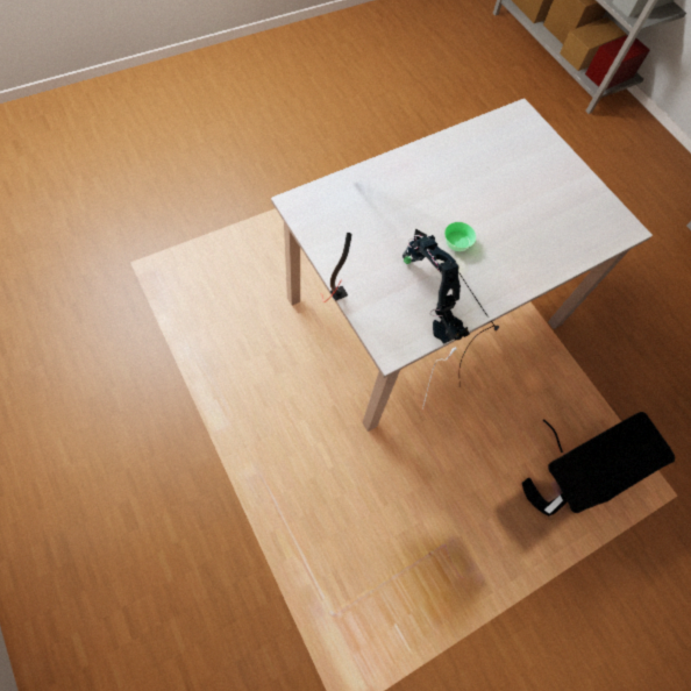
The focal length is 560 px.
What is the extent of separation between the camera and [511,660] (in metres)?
2.09

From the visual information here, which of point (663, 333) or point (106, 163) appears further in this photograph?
point (106, 163)

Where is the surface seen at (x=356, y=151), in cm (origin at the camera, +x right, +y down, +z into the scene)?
(6.3, -109.3, 313.9)

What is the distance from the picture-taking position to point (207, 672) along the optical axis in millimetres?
2001

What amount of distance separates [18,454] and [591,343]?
2.62 metres

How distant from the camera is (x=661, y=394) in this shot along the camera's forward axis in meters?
2.62

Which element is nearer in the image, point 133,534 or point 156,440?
point 133,534

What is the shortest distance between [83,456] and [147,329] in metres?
0.62

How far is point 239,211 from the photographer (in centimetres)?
290.2

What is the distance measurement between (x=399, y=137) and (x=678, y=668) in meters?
2.84

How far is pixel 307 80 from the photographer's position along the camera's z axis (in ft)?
11.01

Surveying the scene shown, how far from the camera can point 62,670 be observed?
6.474 ft

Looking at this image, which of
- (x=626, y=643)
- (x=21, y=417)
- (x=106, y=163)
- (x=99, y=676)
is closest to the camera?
(x=99, y=676)

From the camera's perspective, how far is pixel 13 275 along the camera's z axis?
2645mm

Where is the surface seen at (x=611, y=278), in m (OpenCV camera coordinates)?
(1.385, -0.349, 2.887)

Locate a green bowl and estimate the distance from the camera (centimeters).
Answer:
(461,242), 200.8 centimeters

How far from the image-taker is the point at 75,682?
1.96 m

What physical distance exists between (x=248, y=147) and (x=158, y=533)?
206.3 centimetres
